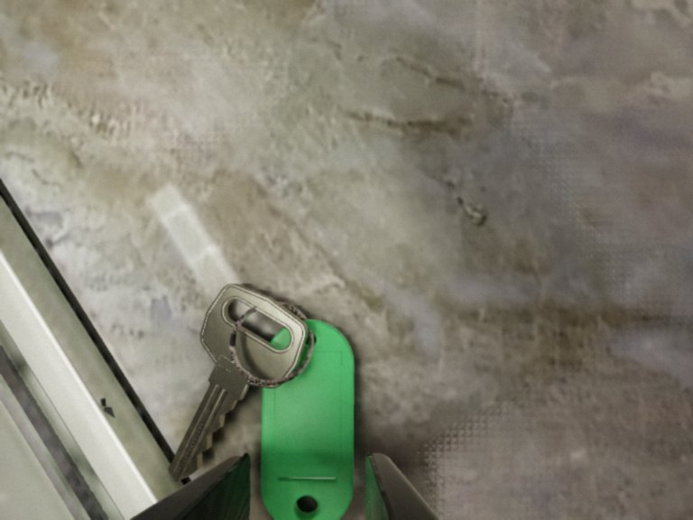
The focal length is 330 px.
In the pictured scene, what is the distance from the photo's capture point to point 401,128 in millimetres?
85

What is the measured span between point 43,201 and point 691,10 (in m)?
0.174

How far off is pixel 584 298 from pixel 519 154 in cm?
4.0

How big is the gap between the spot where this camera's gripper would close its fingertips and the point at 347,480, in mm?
11

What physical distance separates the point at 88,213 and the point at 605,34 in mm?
141

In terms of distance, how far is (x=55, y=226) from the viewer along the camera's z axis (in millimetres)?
85

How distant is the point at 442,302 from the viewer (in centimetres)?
8.4

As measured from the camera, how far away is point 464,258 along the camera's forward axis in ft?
0.276

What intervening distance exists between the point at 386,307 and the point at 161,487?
0.248ft

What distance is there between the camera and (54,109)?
0.086m

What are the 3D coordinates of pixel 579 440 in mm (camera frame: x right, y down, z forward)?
(58, 45, 82)

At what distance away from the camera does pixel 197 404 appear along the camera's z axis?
84mm

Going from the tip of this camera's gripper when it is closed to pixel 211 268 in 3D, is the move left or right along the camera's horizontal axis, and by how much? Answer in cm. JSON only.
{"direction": "left", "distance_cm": 2.5}

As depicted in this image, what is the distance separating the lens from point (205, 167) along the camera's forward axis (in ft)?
0.280

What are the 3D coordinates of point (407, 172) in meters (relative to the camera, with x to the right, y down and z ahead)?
(0.016, -0.022, 0.085)

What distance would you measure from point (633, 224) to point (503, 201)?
1.31 inches

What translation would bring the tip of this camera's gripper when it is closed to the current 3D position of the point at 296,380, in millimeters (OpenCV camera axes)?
(-3, -22, 6)

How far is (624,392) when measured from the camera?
8.3 centimetres

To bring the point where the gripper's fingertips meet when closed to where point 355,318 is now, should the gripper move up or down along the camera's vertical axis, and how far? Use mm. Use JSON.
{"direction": "up", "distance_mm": 36}

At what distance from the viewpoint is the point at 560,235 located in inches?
3.32

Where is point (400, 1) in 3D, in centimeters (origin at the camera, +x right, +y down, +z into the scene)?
(1.4, -6.7, 8.6)

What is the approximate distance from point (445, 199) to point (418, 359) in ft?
0.134
